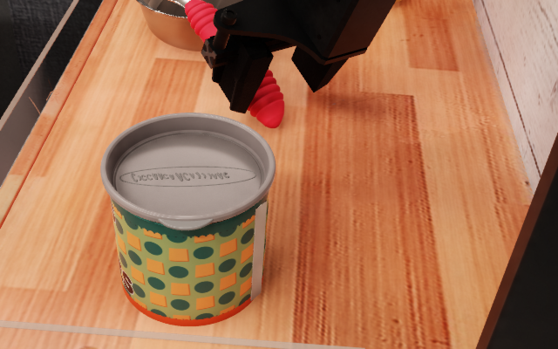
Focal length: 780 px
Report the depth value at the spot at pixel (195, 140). approx. 32.0 cm
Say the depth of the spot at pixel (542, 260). approx. 24.5 cm
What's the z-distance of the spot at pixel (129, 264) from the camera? approx. 30.1 cm
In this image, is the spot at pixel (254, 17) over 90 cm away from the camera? no
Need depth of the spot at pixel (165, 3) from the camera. approx. 51.2 cm
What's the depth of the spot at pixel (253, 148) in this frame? approx. 31.4 cm
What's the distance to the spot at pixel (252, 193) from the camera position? approx. 29.5 cm
